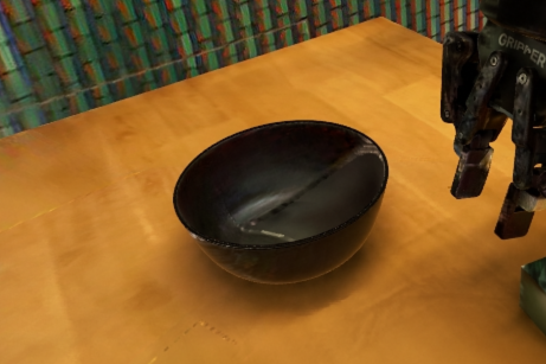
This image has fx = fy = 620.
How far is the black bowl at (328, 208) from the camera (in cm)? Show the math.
Actual size ~ 16.4 cm
Opposite edges: (185, 227), (388, 176)
Size in the image = sqrt((388 - 185)**2 + (227 - 176)**2) = 209 px
Distance = focal length * actual size / size in the image = 620 * 16.4 / 209 = 48.7 cm
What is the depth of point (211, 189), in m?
0.532
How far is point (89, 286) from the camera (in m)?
0.496
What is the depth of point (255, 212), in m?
0.544
